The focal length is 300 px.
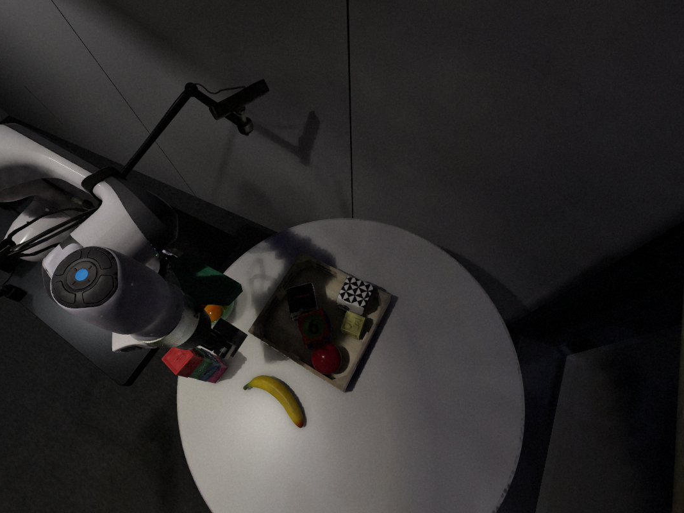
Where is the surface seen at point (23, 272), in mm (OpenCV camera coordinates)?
(-1257, 63, 1068)

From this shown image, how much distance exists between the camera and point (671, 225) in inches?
35.79

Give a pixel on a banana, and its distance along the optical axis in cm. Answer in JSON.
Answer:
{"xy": [295, 414], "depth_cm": 72.9}

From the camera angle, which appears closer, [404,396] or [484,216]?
[404,396]

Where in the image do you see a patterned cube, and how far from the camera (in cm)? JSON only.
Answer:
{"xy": [363, 295], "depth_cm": 81.3}

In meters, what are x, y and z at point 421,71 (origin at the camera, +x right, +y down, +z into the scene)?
(0.212, -0.507, 0.843)

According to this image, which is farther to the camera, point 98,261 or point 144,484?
point 144,484

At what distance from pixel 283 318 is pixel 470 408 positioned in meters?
0.527

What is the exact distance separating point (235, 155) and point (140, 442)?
175.4 cm

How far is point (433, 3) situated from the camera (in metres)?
0.708

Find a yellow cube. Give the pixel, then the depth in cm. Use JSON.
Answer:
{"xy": [352, 319], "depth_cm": 81.2}

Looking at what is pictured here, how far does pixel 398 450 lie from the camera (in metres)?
0.718

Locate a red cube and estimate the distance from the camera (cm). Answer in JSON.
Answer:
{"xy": [187, 365], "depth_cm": 62.7}

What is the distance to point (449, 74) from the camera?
0.821 meters

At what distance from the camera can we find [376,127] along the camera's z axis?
1.063m

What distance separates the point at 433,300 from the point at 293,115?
0.881m

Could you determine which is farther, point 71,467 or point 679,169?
point 71,467

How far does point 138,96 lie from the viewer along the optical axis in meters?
1.597

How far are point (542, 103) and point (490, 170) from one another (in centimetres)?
24.6

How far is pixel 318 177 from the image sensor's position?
4.807 ft

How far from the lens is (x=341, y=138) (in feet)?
3.877
